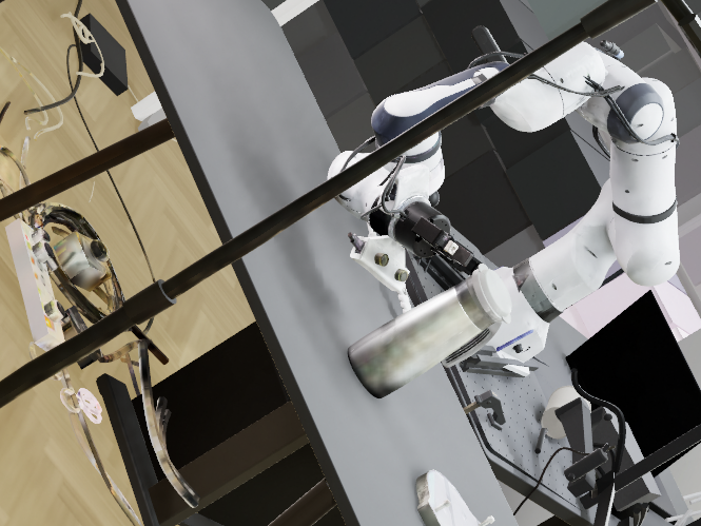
the silver thermos flask located at (402,345) distance from lens (meters): 3.40
the point at (299,342) distance from lens (meters): 3.29
the translucent round lid located at (487,290) distance from lens (meters): 3.37
the point at (563,490) distance from lens (meters): 4.11
the point at (595,73) distance from lens (meters): 3.69
the point at (473,358) distance from lens (meters): 3.94
the point at (482,280) depth estimate (meters): 3.38
the point at (595,73) ↔ the silver thermos flask located at (402,345) distance (meters): 0.60
